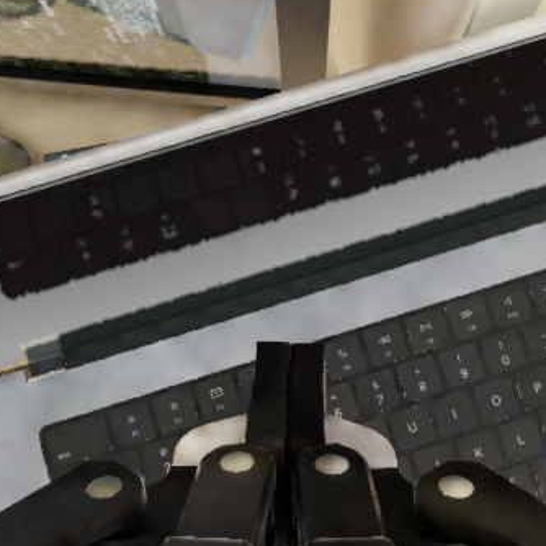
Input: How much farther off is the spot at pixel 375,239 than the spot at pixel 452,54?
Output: ~19.1 cm
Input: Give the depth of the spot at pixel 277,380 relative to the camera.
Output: ~16.8 cm
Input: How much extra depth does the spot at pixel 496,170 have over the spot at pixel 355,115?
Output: ~10.8 cm
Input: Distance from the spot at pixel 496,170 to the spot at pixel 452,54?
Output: ~12.9 cm
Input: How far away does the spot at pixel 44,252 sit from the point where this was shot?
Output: ~21.6 cm
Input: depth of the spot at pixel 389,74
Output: ~16.5 cm
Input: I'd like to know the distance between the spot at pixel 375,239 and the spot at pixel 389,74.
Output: ~19.3 cm
